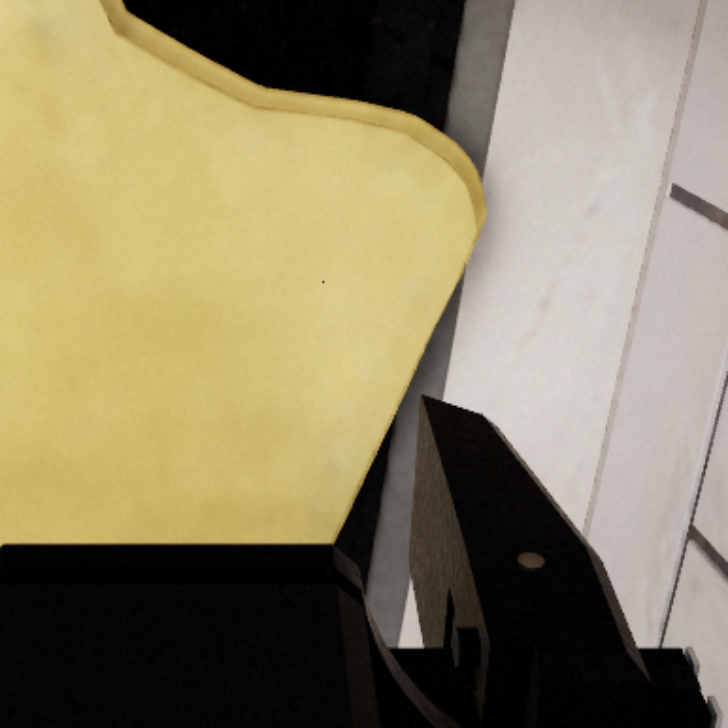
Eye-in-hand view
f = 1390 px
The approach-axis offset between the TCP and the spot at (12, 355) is 66 mm.
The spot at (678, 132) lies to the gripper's right.
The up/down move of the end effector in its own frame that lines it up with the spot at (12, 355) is 17 mm down.
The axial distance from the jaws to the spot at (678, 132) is 92 mm.
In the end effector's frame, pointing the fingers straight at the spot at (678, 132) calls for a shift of 86 mm right and 15 mm up.
